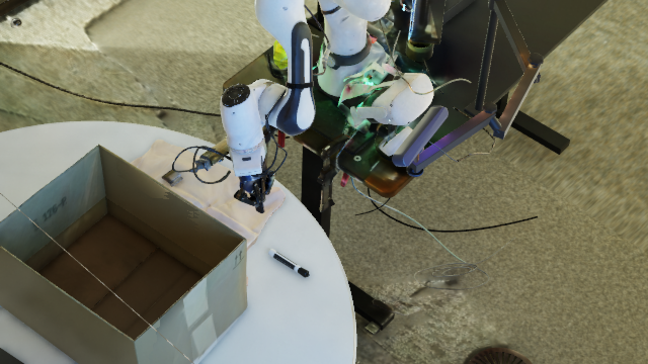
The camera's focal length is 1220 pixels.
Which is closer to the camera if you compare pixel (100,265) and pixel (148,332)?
Of pixel (100,265) and pixel (148,332), the shallower in depth is pixel (148,332).
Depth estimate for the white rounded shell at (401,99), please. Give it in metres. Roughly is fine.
As far as I can tell, the white rounded shell at (401,99) is 3.0 m from the camera.
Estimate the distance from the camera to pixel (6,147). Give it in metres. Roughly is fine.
Pixel (6,147) appears at a camera distance of 3.2 m.
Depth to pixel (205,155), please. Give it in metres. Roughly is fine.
Looking through the camera, pixel (205,155) is about 2.9 m away.
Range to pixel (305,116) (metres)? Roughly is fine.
The estimated depth of pixel (305,116) from the camera is 2.8 m.
